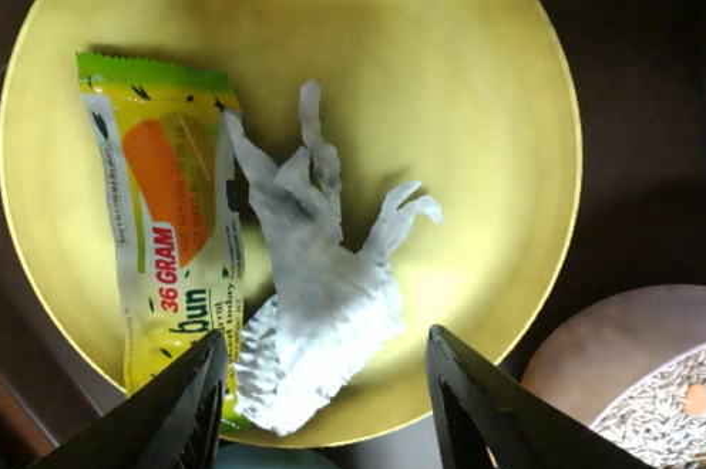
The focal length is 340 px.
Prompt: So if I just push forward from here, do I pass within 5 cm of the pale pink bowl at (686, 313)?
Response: No.

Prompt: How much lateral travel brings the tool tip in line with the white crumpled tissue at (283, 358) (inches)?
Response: Best guess: 0.5 in to the left.

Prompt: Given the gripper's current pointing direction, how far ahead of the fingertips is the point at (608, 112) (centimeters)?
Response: Around 5.8 cm to go.

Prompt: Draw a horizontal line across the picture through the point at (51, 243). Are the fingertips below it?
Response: Yes.

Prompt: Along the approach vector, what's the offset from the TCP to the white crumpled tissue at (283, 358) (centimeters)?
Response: 0.8 cm ahead.

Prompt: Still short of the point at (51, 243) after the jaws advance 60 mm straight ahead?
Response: No.

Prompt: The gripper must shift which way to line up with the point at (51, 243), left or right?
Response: I'd say left.

